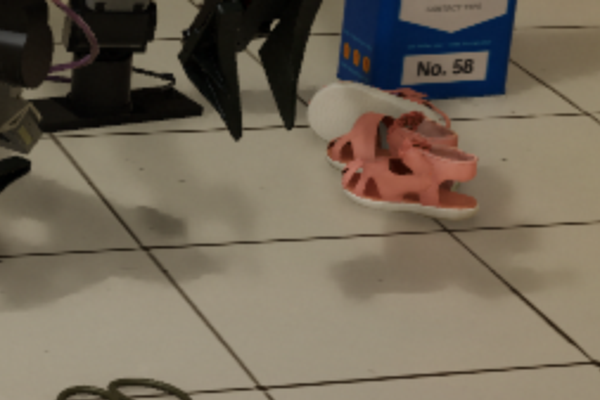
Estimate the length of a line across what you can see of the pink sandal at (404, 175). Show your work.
Real span ≈ 10.9 cm
Edge pixels: (344, 166), (454, 183)
Span in the image = √((454 − 344)² + (183 − 166)²) = 111 px
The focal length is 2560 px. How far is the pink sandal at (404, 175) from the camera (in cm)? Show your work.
Distance = focal length × real span ÷ span in the image = 2560 × 10.9 ÷ 111 = 251.4 cm
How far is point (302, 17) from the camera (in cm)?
209.0
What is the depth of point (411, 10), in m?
2.736
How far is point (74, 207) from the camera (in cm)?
242.3
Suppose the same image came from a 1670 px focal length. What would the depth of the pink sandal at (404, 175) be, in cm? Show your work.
Distance = focal length × real span ÷ span in the image = 1670 × 10.9 ÷ 111 = 164.0 cm
